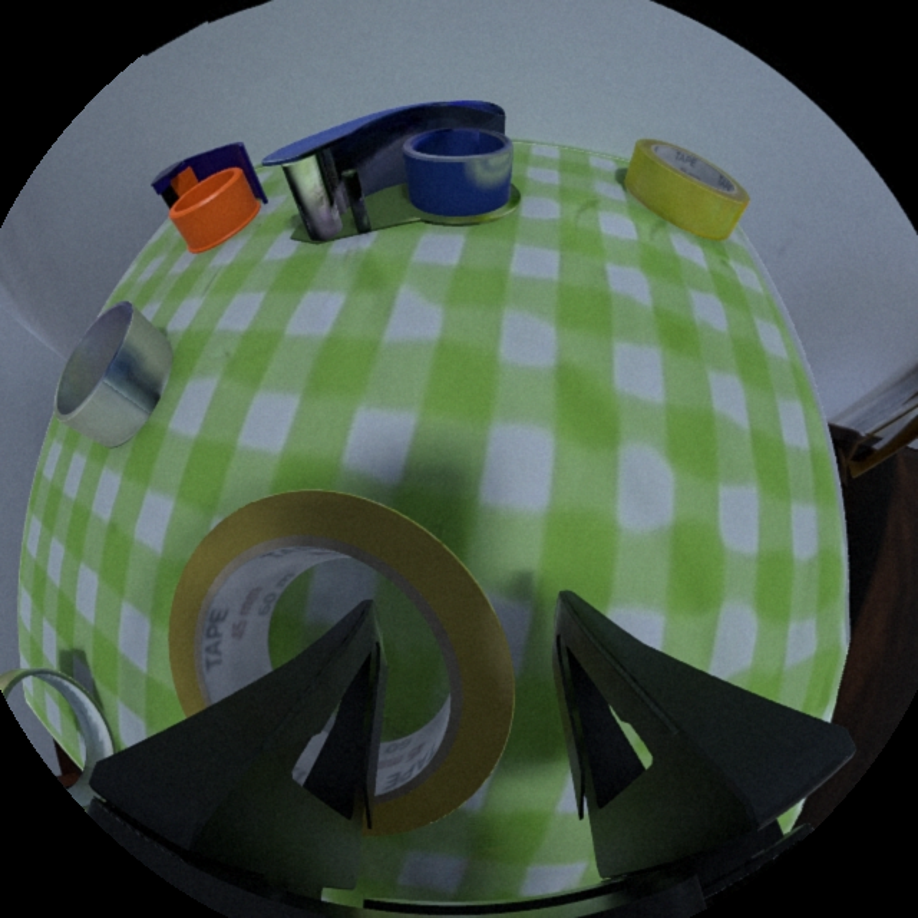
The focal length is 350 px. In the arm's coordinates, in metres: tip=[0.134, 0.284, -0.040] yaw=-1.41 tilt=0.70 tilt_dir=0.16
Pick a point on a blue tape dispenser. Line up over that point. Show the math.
Blue tape dispenser: pixel (443, 148)
Spot straight below the gripper: (465, 608)
Error right in the image ≈ 0.002 m
Error up in the image ≈ 0.285 m
Image right, in the arm's axes = (cos(yaw), sin(yaw)) = (cos(-1.41), sin(-1.41)) = (0.160, -0.987)
Image up, in the arm's axes = (-sin(yaw), cos(yaw)) = (0.987, 0.160)
Move = error right * image right + error up * image up = 0.002 * (0.160, -0.987) + 0.285 * (0.987, 0.160) = (0.282, 0.044) m
New position = tip + move = (0.134, 0.284) + (0.282, 0.044) = (0.416, 0.328) m
Distance to move = sqrt(0.282^2 + 0.044^2) = 0.285 m
Already lined up (within 0.02 m)? 0.285 >= 0.02, so no
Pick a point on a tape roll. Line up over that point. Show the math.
Tape roll: pixel (118, 356)
Spot straight below the gripper: (465, 608)
Error right in the image ≈ -0.175 m
Error up in the image ≈ 0.110 m
Image right, in the arm's axes = (cos(yaw), sin(yaw)) = (cos(-1.41), sin(-1.41)) = (0.160, -0.987)
Image up, in the arm's axes = (-sin(yaw), cos(yaw)) = (0.987, 0.160)
Move = error right * image right + error up * image up = -0.175 * (0.160, -0.987) + 0.110 * (0.987, 0.160) = (0.081, 0.190) m
New position = tip + move = (0.134, 0.284) + (0.081, 0.190) = (0.215, 0.474) m
Distance to move = sqrt(0.081^2 + 0.190^2) = 0.207 m
Already lined up (within 0.02 m)? 0.207 >= 0.02, so no
